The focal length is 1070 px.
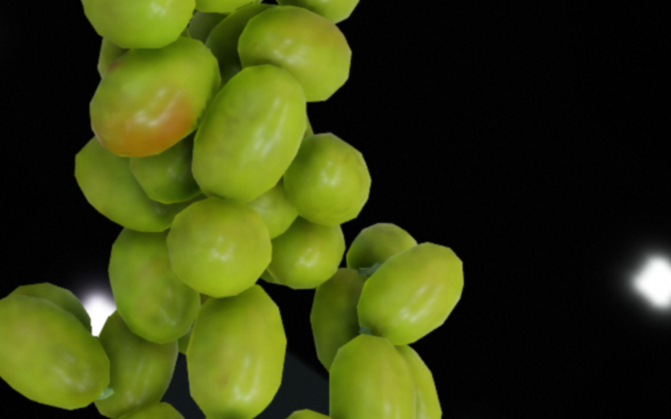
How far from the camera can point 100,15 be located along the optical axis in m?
0.203

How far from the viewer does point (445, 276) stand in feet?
0.842

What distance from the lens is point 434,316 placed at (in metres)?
0.255

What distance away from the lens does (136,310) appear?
0.800ft

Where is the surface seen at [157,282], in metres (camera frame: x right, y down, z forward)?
(-0.040, 0.017, 0.244)

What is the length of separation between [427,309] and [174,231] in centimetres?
7.1

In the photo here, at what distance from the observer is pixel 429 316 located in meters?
0.254

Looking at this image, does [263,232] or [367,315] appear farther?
[367,315]

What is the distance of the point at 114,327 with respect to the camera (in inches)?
10.06

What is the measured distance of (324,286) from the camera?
0.276m

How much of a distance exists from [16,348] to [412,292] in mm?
89

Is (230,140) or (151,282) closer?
(230,140)

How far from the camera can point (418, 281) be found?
0.831 feet

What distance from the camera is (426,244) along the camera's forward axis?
0.263 metres

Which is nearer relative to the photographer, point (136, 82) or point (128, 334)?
point (136, 82)

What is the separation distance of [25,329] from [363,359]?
2.89 inches

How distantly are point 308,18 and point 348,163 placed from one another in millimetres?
36

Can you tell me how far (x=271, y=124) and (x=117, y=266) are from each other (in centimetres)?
6.1

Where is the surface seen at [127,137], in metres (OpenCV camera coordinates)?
(-0.039, -0.014, 0.205)

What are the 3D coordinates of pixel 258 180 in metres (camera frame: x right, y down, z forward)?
(-0.015, -0.006, 0.214)

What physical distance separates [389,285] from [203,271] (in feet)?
0.196
